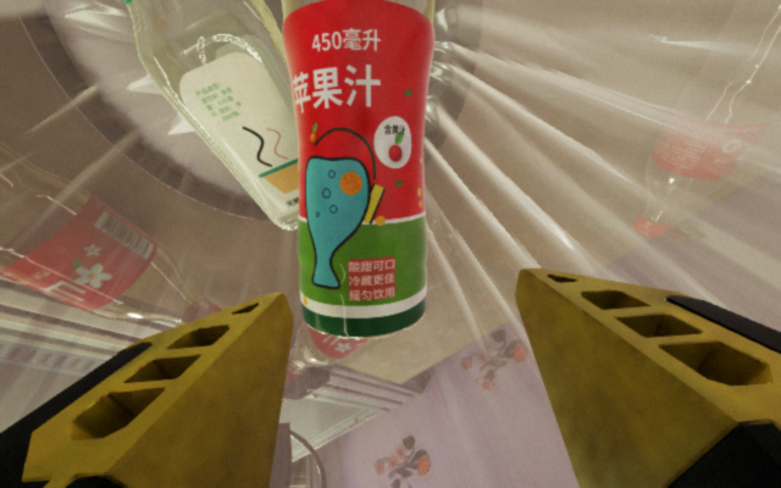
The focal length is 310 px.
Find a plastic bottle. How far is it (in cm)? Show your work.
Location: (371, 186)
Edges: (298, 169), (423, 169)
Size in the image = 423 − 298 = 125 px
Actual size ≈ 5.2 cm
Depth = focal length × actual size ÷ size in the image = 310 × 5.2 ÷ 125 = 12.9 cm
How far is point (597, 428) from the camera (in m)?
0.066
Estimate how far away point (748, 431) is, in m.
0.037
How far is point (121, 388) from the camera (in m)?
0.056
